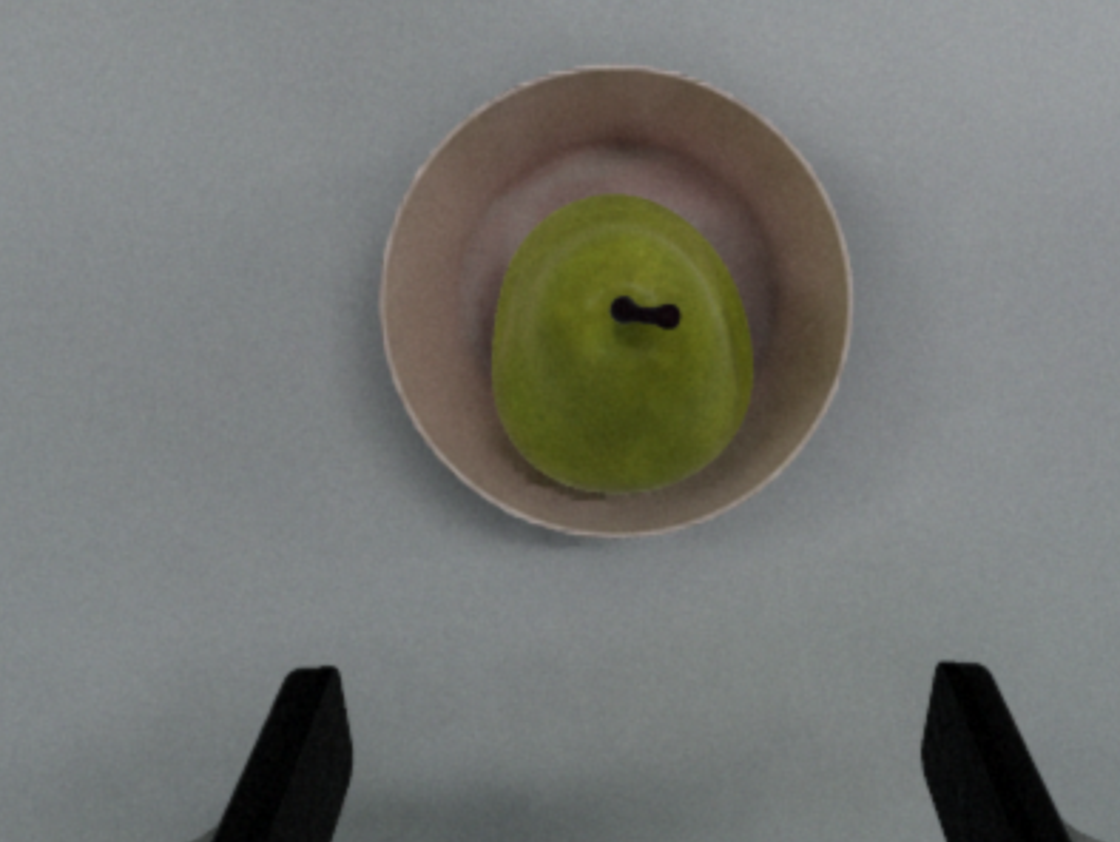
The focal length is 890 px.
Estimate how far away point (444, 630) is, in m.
0.269
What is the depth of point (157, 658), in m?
0.270
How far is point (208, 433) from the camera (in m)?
0.269
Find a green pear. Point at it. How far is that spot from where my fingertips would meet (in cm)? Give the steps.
Where the fingertips would meet: at (636, 645), depth ~ 14.1 cm
Green pear: at (601, 354), depth ~ 17.9 cm
Forward = object depth - fingertip depth = 17.9 - 14.1 = 3.8 cm
Right of the fingertips ~ -0.7 cm
Down from the fingertips ~ -4.4 cm
Straight-line distance = sqrt(forward**2 + right**2 + down**2) = sqrt(3.8**2 + (-0.7)**2 + (-4.4)**2) = 5.9 cm
